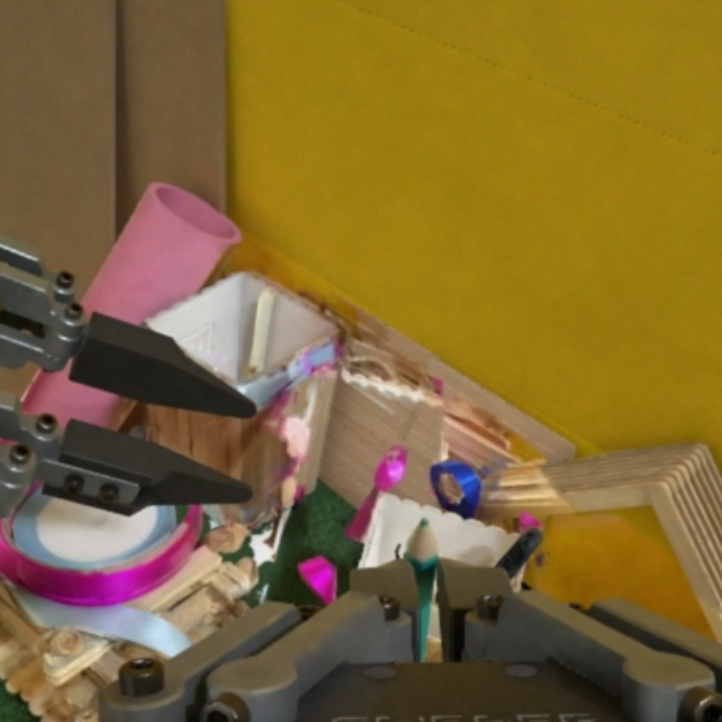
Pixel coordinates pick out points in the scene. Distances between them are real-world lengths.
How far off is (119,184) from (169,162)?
0.074 meters

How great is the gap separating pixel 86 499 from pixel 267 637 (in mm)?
155

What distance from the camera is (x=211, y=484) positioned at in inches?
11.44

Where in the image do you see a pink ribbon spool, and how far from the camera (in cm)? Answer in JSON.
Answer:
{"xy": [113, 580], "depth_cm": 47.9}

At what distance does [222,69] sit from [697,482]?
356mm

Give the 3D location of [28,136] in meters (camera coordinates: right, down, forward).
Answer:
(-0.247, -0.167, 0.737)

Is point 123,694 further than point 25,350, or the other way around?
point 25,350

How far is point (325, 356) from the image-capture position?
1.900 feet

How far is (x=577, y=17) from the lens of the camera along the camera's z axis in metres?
0.398

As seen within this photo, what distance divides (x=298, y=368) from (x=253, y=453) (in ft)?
0.189

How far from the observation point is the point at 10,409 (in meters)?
0.257

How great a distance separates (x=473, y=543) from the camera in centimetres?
46.3

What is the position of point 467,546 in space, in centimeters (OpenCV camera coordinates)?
(5.1, 9.0, 46.6)

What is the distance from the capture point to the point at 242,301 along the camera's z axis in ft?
2.064

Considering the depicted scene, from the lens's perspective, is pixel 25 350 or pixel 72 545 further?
pixel 72 545

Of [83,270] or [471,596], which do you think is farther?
[83,270]

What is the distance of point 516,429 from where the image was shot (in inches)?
20.63

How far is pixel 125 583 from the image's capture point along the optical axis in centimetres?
48.3
